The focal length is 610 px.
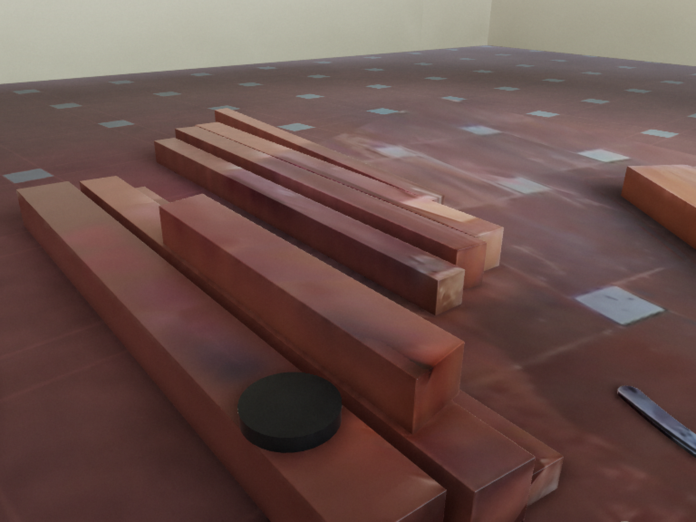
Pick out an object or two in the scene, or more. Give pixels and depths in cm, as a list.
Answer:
- black lid (281, 427): 38.3 cm
- wooden block (398, 266): 67.7 cm
- long flat strip (644, 411): 50.4 cm
- wooden offcut (417, 352): 40.5 cm

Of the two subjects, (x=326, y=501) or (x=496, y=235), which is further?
(x=496, y=235)

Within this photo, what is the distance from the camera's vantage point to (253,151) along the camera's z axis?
1049 mm

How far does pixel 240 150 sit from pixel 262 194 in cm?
20.7

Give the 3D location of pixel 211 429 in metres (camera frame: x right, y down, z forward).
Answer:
(-0.100, 0.123, 0.445)

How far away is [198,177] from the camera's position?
1.04 metres

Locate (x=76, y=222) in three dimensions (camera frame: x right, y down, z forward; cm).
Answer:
(-32.9, -4.7, 73.5)

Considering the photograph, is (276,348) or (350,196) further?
(350,196)

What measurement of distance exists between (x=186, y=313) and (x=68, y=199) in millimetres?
378

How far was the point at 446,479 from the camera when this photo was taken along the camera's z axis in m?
0.37

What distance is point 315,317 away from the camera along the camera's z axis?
456mm

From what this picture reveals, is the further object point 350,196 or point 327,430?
point 350,196

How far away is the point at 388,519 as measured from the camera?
334 mm

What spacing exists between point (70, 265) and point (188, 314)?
0.24m

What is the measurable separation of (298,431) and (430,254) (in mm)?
355

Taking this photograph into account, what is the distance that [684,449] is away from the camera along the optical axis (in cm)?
46.7

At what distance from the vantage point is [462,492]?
363 millimetres

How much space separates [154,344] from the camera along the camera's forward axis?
0.51 meters
